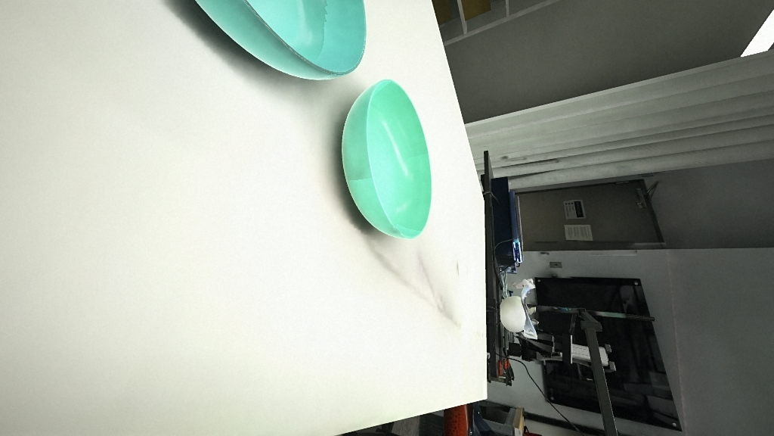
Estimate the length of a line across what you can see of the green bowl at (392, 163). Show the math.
True size ≈ 12.5 cm
Edge pixels: (372, 84), (400, 238)
Size in pixels = √((400 - 372)² + (238 - 84)²) = 157 px
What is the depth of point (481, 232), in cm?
100.3
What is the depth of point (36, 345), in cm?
7.7
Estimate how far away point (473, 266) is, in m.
0.77
